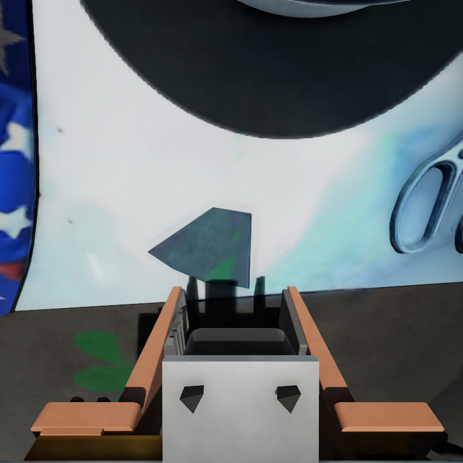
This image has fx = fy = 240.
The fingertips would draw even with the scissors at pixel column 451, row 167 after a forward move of 7.2 cm.
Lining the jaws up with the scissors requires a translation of 15.6 cm right and 6.3 cm up.
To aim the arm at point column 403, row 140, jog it 12.2 cm right and 8.0 cm up.
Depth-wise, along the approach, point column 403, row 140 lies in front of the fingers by 8.0 cm.
